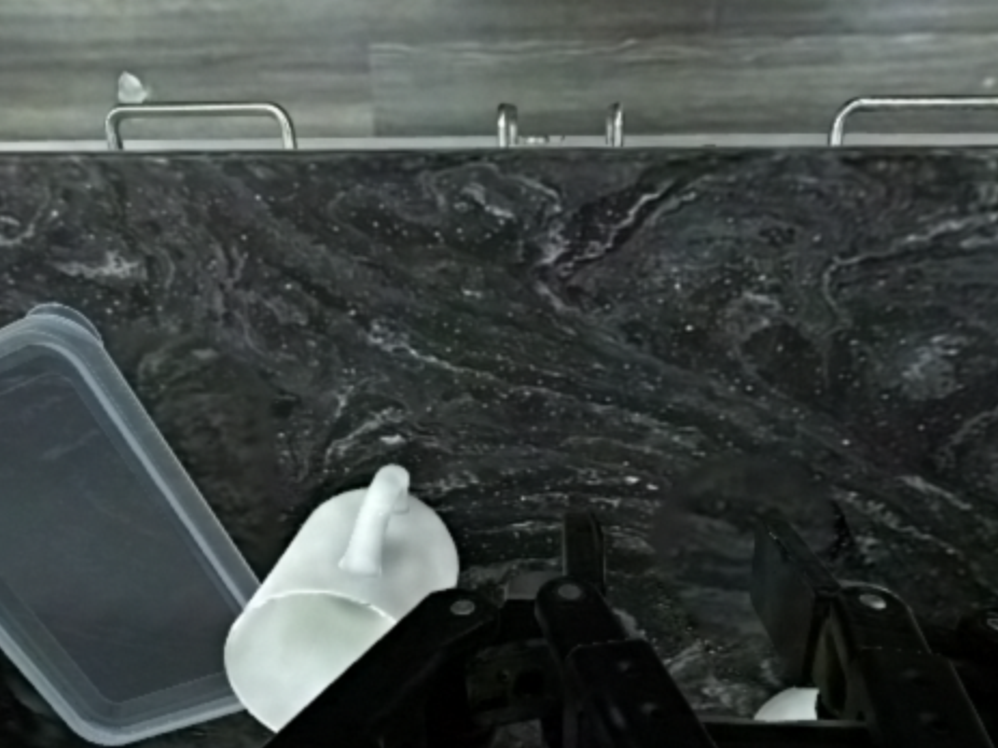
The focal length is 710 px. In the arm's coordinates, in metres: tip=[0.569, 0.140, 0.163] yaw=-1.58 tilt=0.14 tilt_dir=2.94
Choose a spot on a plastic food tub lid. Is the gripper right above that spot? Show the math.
Plastic food tub lid: pixel (7, 440)
Spot straight below the gripper: (626, 366)
Error right in the image ≈ -0.286 m
Error up in the image ≈ -0.044 m
Image right, in the arm's axes = (cos(yaw), sin(yaw)) = (cos(-1.58), sin(-1.58)) = (-0.009, -1.000)
Image up, in the arm's axes = (-sin(yaw), cos(yaw)) = (1.000, -0.009)
Move = error right * image right + error up * image up = -0.286 * (-0.009, -1.000) + (-0.044) * (1.000, -0.009) = (-0.041, 0.286) m
Target = tip + move = (0.569, 0.140) + (-0.041, 0.286) = (0.528, 0.426) m
Distance to move = sqrt((-0.041)^2 + 0.286^2) = 0.289 m
Lined up (within 0.02 m)? 0.289 >= 0.02, so no
